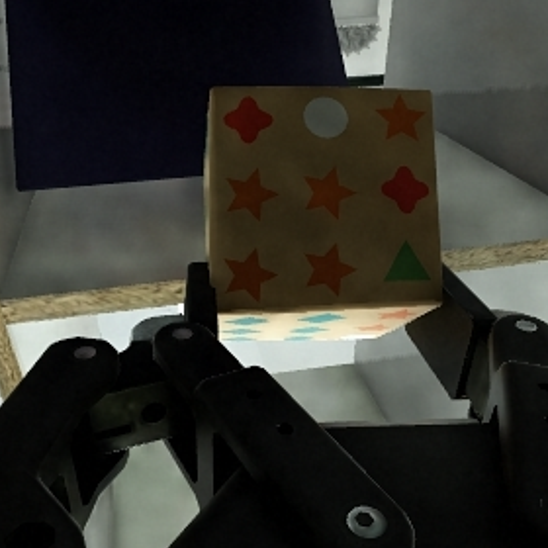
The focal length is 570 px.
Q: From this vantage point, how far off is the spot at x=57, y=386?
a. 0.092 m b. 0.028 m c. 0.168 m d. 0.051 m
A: a
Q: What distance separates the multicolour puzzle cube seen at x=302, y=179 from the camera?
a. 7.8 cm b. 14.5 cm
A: b
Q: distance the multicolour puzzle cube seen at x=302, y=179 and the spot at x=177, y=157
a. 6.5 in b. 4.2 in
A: a
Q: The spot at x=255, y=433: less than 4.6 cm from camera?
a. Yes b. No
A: b
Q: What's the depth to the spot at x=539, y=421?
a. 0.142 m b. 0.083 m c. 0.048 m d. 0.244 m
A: b
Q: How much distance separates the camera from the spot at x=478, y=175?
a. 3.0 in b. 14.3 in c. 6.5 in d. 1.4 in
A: b
